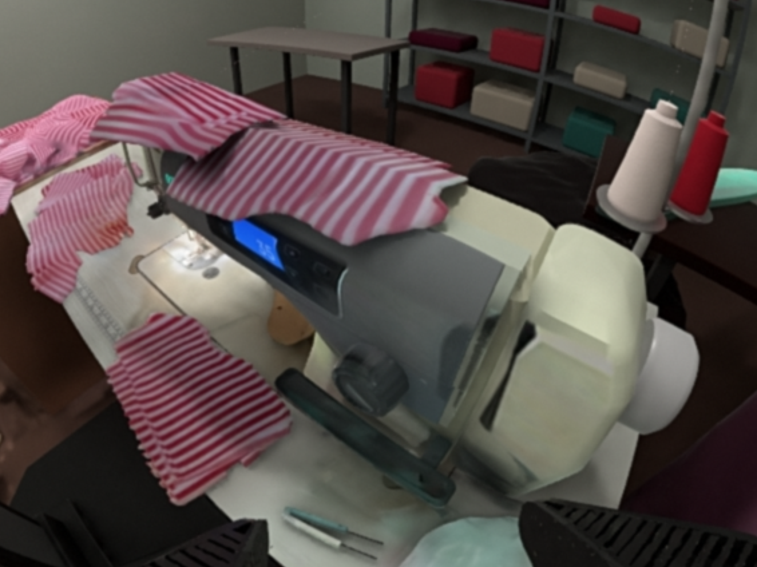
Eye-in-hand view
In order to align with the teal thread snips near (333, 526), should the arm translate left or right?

Left.

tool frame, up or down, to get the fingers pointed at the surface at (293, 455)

Move the gripper down.

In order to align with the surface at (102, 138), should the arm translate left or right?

Left.

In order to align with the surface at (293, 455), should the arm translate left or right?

Left.

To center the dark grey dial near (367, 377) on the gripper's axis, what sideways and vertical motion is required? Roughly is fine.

Right 1 centimeter; down 4 centimeters.

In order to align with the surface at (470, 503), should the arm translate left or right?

Right.

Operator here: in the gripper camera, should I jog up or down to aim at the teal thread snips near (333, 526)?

Down.

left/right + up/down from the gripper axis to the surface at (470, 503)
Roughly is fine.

Move the gripper 11 centimeters right and 18 centimeters down.

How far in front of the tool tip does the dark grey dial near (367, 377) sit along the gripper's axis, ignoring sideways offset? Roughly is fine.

~19 centimeters.

